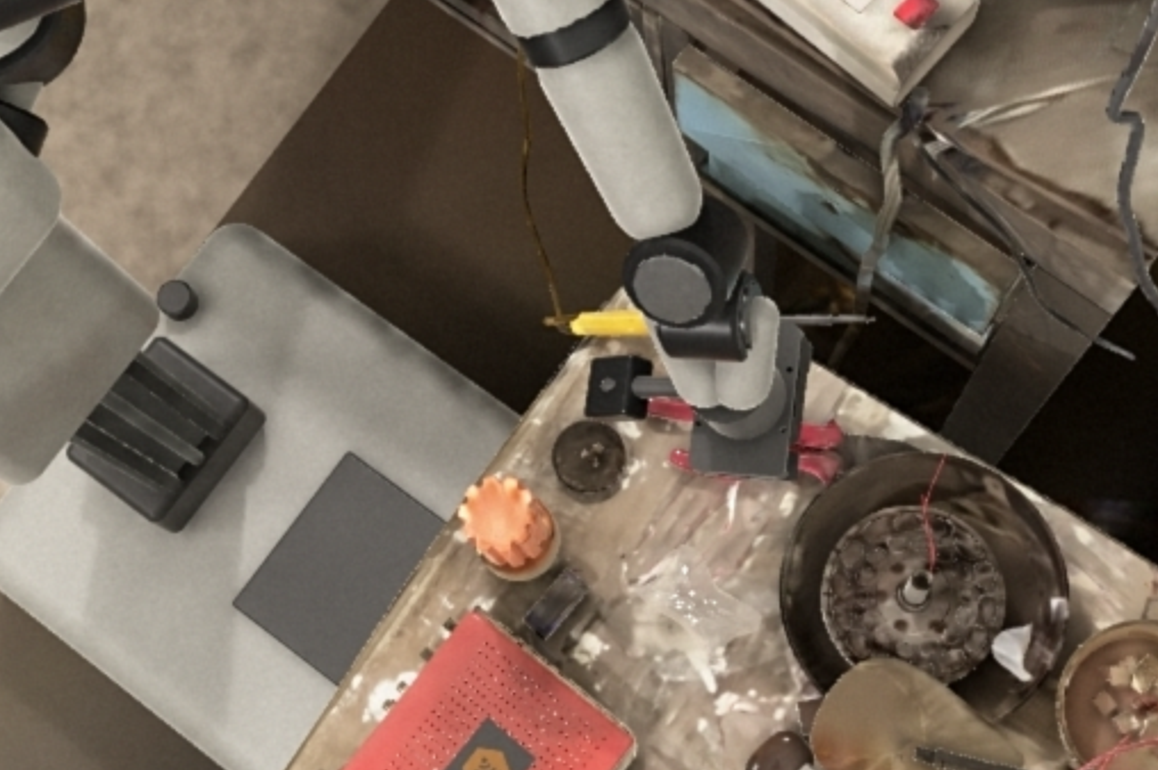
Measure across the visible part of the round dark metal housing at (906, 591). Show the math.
True span: about 12.3 cm
Edges: (847, 533), (977, 662)
Span in pixels = sqrt((977 - 847)^2 + (662 - 533)^2) = 183 px
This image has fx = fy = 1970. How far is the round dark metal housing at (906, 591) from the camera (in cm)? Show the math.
Depth = focal length * true span / span in pixels = 1970 * 12.3 / 183 = 132.4 cm
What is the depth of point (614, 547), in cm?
142.2
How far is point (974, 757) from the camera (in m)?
1.298
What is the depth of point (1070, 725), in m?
1.320
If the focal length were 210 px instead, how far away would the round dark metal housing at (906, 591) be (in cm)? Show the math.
Depth = focal length * true span / span in pixels = 210 * 12.3 / 183 = 14.1 cm
